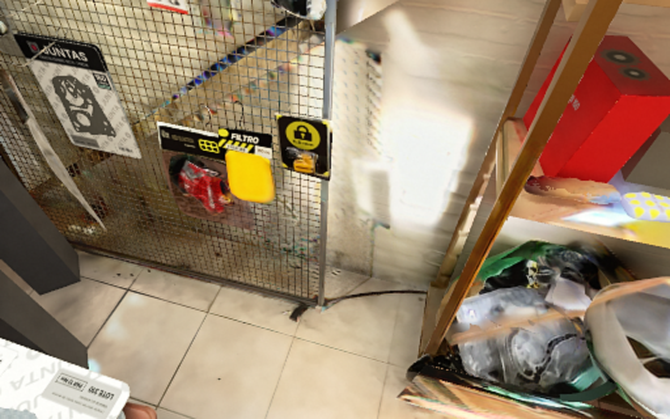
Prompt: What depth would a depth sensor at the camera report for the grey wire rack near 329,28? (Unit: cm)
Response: 81.3 centimetres.

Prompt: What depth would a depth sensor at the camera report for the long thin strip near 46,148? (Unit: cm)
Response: 125.5 centimetres.

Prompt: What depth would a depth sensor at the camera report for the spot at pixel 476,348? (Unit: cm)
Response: 106.7 centimetres.

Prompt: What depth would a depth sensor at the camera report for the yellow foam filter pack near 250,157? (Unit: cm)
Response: 106.3 centimetres.

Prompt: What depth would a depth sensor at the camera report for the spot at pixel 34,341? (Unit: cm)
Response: 104.7 centimetres.

